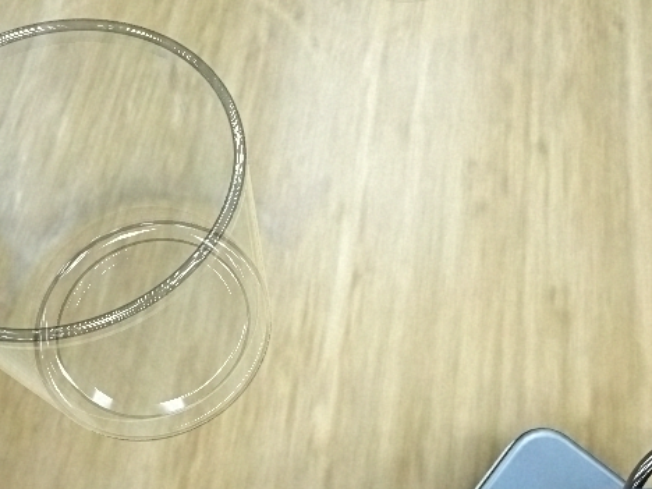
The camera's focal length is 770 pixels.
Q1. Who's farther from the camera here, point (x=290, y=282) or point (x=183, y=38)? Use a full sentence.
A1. As for point (x=290, y=282) and point (x=183, y=38), the farther away is point (x=183, y=38).

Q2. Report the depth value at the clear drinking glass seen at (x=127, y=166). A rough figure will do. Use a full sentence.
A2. The picture puts the clear drinking glass seen at (x=127, y=166) at a depth of 25 cm.

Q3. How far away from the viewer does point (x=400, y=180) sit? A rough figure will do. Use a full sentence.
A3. Point (x=400, y=180) has a depth from the camera of 29 cm.

